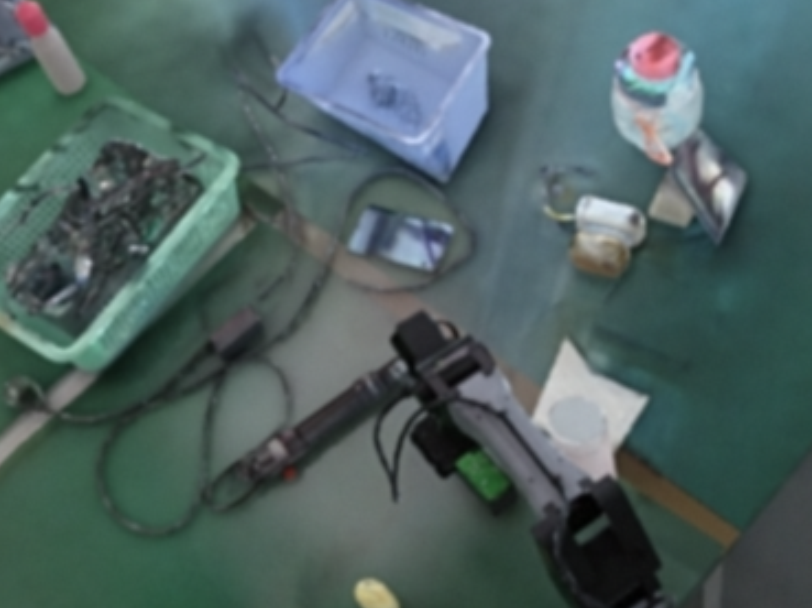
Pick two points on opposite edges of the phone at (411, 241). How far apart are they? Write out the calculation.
Actual span: about 13.9 cm
Edges: (356, 228), (444, 250)
Apparent span = sqrt((444 - 356)^2 + (250 - 228)^2) = 91 px
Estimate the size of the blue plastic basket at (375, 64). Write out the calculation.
Actual span: about 30.5 cm
Edges: (317, 19), (481, 118)
Apparent span = sqrt((481 - 317)^2 + (118 - 19)^2) = 192 px
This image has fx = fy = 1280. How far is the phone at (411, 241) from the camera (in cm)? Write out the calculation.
Distance = focal length * actual span / apparent span = 1280 * 13.9 / 91 = 195.5 cm
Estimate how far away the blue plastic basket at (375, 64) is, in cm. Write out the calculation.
Distance = focal length * actual span / apparent span = 1280 * 30.5 / 192 = 203.3 cm
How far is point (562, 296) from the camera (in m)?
1.771
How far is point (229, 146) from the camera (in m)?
2.015
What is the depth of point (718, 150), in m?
1.836
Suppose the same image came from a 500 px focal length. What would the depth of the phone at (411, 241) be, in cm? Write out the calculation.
Distance = focal length * actual span / apparent span = 500 * 13.9 / 91 = 76.4 cm
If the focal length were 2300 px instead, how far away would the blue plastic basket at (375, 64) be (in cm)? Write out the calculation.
Distance = focal length * actual span / apparent span = 2300 * 30.5 / 192 = 365.4 cm
